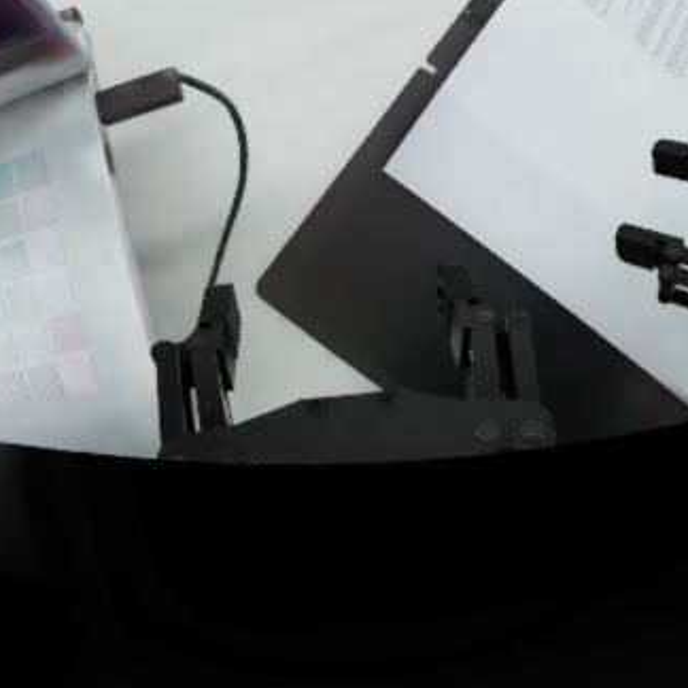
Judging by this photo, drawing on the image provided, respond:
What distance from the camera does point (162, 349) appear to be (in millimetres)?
152

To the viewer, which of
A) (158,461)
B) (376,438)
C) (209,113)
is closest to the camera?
(158,461)

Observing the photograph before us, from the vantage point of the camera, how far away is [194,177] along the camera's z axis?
13.69 inches

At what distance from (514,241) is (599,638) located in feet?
1.159

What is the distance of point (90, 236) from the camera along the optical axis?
22.0 centimetres

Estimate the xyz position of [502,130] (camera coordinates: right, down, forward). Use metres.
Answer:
(0.099, -0.127, 0.320)

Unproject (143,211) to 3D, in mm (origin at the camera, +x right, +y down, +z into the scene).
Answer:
(-133, -84, 350)

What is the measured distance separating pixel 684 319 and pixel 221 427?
0.335 meters

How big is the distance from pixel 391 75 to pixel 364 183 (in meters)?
0.077

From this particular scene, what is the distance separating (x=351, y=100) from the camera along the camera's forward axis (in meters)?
0.343

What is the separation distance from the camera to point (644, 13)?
0.326m

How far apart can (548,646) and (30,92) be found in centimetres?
27.2

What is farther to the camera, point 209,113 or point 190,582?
point 209,113

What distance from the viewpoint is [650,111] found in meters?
0.317

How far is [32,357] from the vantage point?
0.225m

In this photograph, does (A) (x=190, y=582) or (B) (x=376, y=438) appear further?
(B) (x=376, y=438)

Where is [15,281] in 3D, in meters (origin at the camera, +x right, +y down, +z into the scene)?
(-0.145, -0.021, 0.221)

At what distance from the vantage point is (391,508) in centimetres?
2.1

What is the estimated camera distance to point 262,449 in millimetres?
126

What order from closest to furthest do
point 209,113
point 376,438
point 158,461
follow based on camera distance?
point 158,461, point 376,438, point 209,113

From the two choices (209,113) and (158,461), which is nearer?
(158,461)

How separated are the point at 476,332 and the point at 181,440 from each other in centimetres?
8.2
